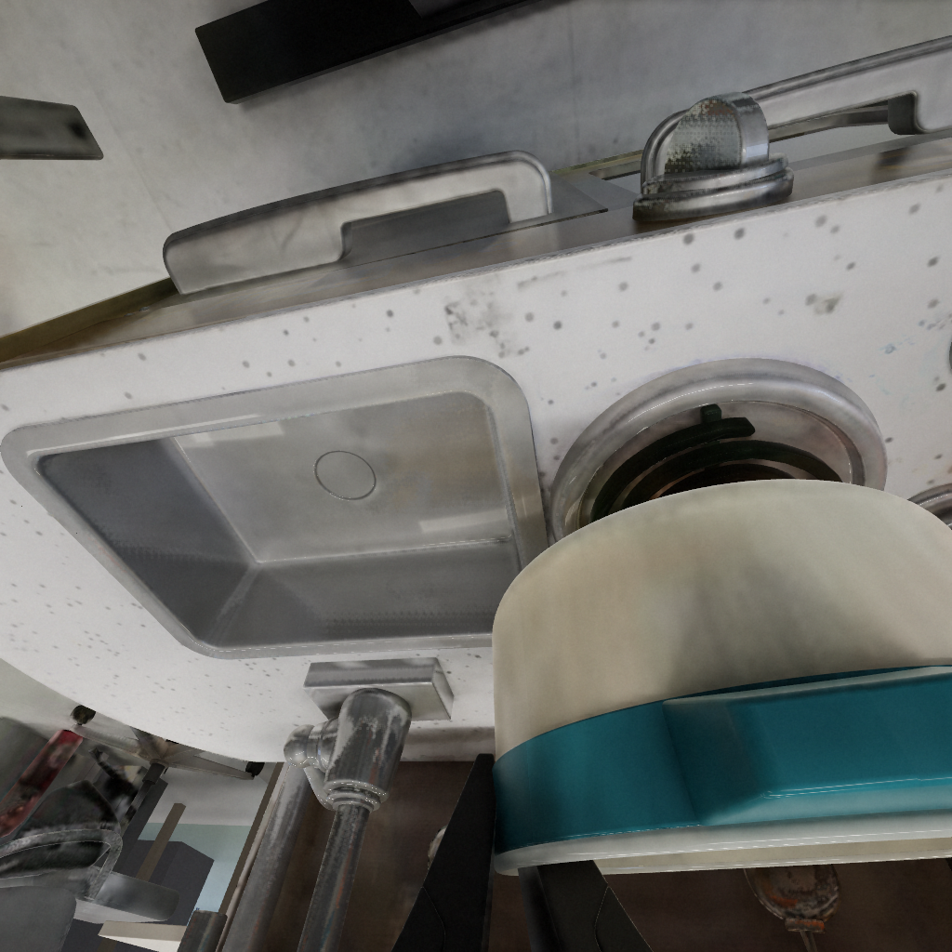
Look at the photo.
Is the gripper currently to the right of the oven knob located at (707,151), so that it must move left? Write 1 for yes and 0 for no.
0
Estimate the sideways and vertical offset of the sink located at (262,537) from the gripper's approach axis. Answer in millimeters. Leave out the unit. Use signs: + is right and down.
[-167, 55]
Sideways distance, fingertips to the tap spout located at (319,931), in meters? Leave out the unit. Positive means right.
-0.08
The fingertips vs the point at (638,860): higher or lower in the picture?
higher
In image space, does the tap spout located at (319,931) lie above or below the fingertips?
below
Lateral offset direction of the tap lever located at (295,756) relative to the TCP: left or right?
left
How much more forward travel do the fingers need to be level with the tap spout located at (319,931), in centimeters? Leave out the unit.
4
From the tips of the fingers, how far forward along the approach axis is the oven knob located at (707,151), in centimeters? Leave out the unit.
12
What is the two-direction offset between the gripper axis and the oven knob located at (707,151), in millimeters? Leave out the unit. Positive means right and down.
[78, -159]
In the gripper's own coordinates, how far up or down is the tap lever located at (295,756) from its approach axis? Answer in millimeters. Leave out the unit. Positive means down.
157
